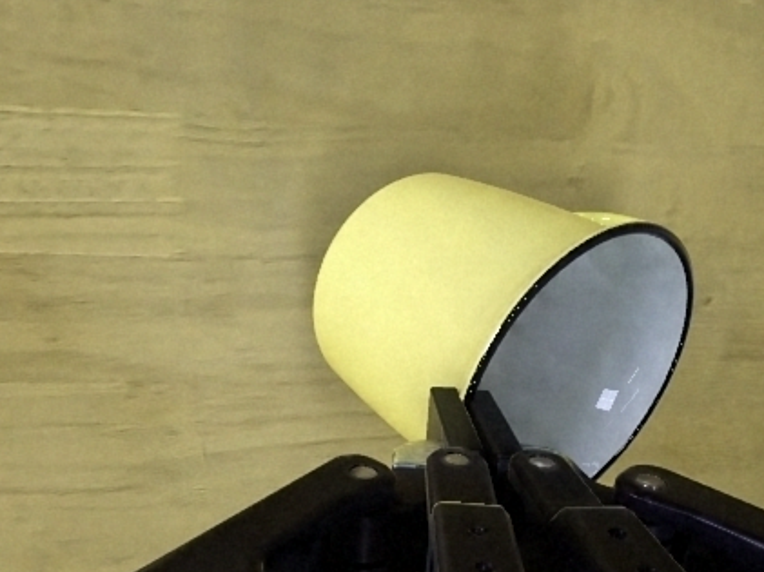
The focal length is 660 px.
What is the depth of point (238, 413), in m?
0.28
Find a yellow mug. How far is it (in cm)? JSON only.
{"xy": [547, 324], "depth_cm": 24.4}
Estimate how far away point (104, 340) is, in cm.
25.6
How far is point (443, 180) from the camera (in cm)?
21.2
